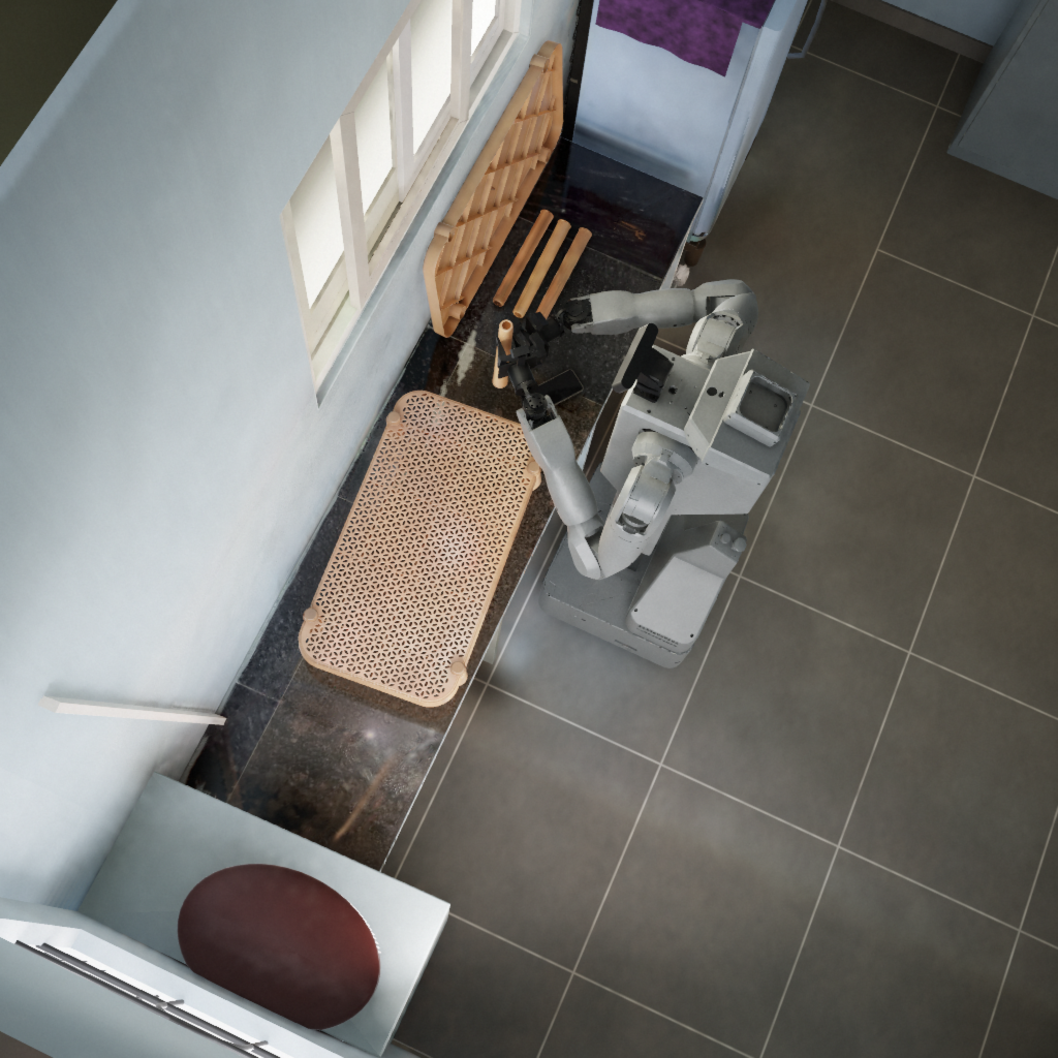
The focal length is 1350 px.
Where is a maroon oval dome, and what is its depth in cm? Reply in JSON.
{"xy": [311, 979], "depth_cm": 289.4}
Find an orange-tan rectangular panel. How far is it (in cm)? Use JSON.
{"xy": [487, 208], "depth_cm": 390.5}
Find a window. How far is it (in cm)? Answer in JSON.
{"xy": [461, 43], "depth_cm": 312.7}
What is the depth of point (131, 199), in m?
1.857
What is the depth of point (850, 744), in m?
4.274
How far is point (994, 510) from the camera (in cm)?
456.0
